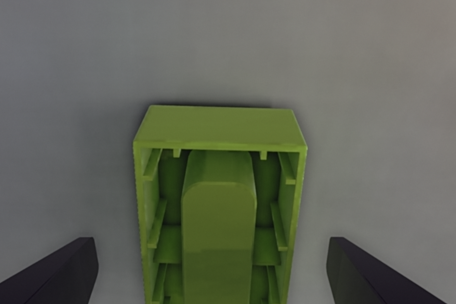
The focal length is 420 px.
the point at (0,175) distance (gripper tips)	5.8 cm.
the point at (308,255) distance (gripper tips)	3.6 cm.
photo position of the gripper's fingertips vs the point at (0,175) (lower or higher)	Lower.
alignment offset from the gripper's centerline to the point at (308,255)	2.6 cm to the right, then 1.6 cm down.
